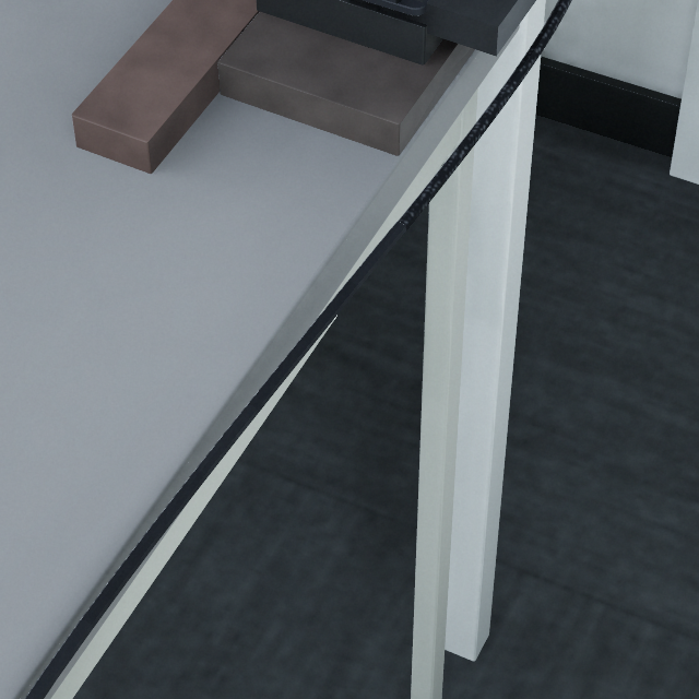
Measured from the camera, the surface at (617, 285) is 1.72 m away.
The surface at (109, 310) appears at a camera distance of 0.77 m.
Along the optical axis, the surface at (461, 525) is offset behind the surface at (84, 12) by 0.47 m.
The distance from the camera to the surface at (210, 563) minus the distance to the surface at (243, 365) comes out to 0.78 m.
Measured in 3D, the distance from the surface at (617, 285) to the surface at (109, 310) is 1.01 m.
